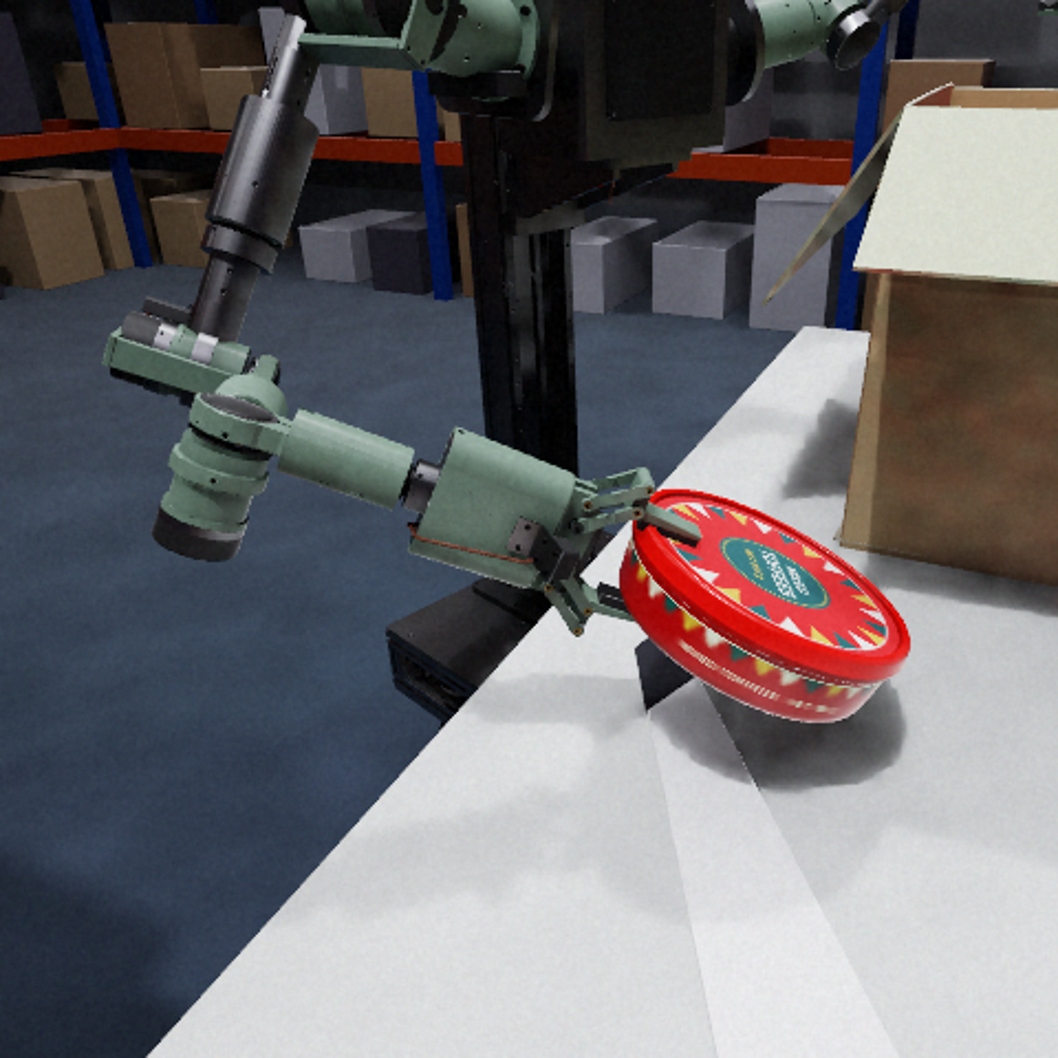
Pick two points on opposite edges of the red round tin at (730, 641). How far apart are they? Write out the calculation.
Actual size ≈ 20.2 cm
Opposite edges: (619, 574), (850, 715)
Size in the image = √((850 − 619)² + (715 − 574)²) = 271 px
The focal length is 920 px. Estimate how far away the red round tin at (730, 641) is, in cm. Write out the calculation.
Distance from the camera = focal length × actual size / size in the image = 920 × 20.2 / 271 = 68.6 cm
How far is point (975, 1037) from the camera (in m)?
0.554
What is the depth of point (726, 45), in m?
1.237
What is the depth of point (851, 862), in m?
0.672
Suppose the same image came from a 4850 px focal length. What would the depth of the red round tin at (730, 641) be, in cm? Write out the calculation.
Distance from the camera = focal length × actual size / size in the image = 4850 × 20.2 / 271 = 361.5 cm
